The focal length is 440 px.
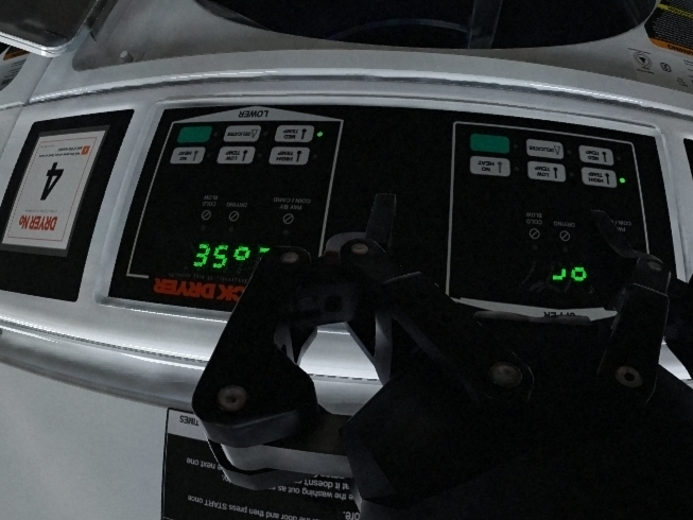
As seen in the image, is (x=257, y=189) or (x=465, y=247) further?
(x=257, y=189)

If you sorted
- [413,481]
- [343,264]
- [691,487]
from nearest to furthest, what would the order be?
[691,487], [413,481], [343,264]

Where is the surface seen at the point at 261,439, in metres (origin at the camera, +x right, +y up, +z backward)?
(-0.017, -0.033, -0.077)

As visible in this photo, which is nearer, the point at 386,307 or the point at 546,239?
the point at 386,307

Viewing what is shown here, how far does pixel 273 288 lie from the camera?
0.343 feet

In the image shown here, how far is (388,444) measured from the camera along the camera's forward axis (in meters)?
0.071

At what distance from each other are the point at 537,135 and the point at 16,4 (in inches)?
17.65

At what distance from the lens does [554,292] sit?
0.684 feet

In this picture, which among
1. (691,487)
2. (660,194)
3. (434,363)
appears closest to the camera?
(691,487)

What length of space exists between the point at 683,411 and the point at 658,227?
0.622 feet

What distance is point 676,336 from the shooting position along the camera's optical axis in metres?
0.108

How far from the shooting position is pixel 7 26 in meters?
0.269

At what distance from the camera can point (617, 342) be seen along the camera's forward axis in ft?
0.254

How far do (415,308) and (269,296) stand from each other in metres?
0.034

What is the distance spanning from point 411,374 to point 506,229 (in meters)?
0.160

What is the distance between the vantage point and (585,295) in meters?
0.206

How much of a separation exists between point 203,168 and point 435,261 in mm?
150

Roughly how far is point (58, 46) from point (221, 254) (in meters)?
0.261

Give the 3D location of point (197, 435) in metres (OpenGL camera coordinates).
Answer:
(-0.080, -0.090, -0.209)

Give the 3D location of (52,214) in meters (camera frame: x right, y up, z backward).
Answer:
(-0.211, 0.030, -0.265)

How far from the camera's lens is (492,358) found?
76 mm

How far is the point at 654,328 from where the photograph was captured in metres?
0.080

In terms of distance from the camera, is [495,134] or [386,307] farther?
[495,134]
